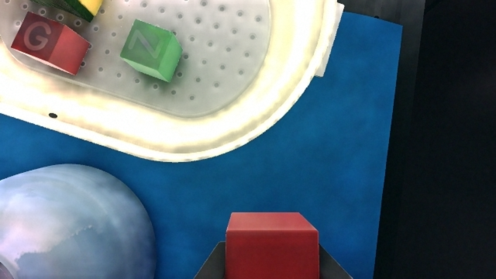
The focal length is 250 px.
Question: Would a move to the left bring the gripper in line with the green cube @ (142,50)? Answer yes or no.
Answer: Yes

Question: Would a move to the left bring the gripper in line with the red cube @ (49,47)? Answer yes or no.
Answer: Yes

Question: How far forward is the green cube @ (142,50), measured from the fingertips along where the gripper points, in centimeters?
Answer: Estimated 11.3 centimeters.

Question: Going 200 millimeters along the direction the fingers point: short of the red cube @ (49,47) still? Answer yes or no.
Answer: No

